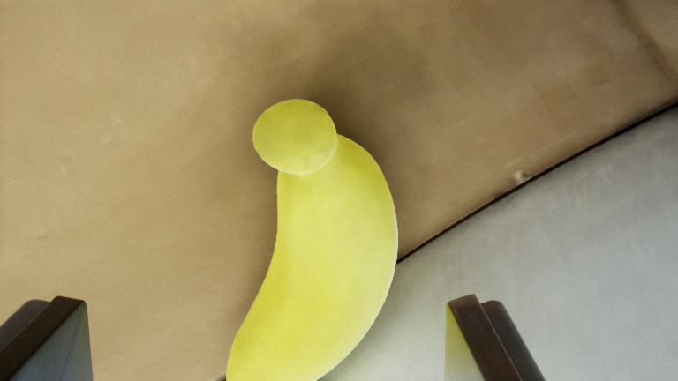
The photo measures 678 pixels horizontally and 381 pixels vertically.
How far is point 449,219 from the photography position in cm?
20.7

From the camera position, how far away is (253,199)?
0.637 ft

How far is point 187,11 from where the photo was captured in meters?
0.156

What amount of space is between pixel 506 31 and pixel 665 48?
3.5 cm

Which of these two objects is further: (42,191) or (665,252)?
(42,191)

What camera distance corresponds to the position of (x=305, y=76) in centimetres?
17.0

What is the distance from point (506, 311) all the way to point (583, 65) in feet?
0.319

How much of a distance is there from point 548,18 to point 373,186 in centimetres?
5.2

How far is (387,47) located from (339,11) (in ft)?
0.047

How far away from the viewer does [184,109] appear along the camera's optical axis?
0.568 ft

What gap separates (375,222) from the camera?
163mm

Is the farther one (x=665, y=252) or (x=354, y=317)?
(x=354, y=317)

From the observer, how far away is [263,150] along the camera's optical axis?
14.3 cm

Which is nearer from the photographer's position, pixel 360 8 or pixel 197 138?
pixel 360 8

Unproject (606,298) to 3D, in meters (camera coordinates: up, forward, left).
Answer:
(-0.023, 0.154, -0.056)

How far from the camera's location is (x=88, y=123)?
0.172 m

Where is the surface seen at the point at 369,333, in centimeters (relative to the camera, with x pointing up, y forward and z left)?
(-4.0, 20.5, -0.8)
